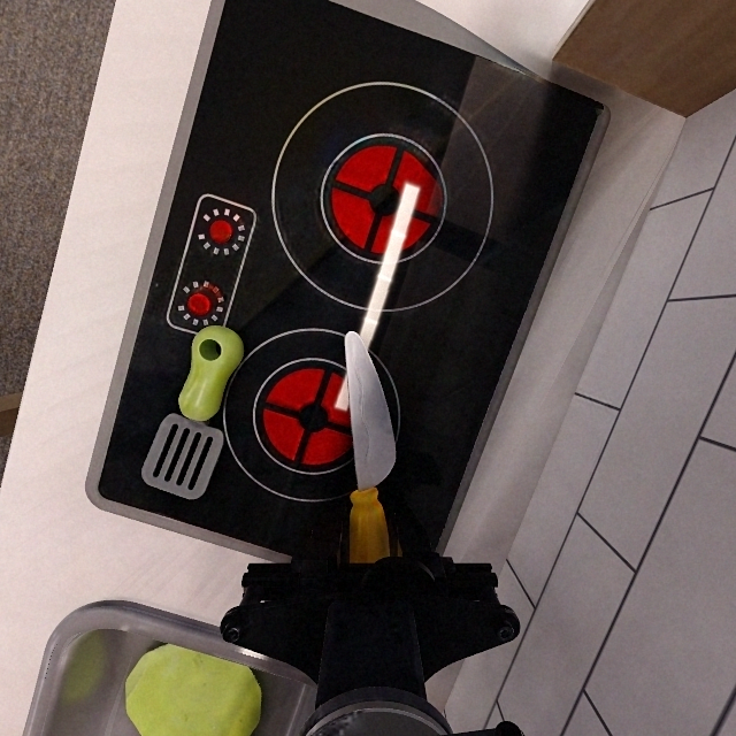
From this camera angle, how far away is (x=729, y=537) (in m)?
0.104

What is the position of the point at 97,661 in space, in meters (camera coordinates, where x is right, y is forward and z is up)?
(-0.176, 0.240, -0.191)

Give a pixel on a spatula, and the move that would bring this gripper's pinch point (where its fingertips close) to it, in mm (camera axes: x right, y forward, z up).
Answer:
(200,382), offset (-78, -16, 72)

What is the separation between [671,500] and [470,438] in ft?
0.277

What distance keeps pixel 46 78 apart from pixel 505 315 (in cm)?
97.8

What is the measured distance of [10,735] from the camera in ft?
0.710

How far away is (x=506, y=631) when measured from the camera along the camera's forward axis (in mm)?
124

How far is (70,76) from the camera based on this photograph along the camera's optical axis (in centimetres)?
68.7

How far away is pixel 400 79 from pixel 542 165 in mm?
78

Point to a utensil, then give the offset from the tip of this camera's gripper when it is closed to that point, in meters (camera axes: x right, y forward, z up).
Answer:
(370, 423), offset (0.000, -0.011, 0.052)

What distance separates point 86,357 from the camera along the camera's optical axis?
0.625 ft

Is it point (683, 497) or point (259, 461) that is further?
point (259, 461)

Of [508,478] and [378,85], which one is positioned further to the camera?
[508,478]

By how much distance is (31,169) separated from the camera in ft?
2.315

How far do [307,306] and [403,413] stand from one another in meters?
0.073

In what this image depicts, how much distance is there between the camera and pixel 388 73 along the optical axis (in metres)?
0.172

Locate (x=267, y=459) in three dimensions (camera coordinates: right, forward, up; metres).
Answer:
(-0.053, 0.194, -0.048)

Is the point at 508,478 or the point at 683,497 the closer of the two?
the point at 683,497

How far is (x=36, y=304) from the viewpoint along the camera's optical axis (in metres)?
0.736
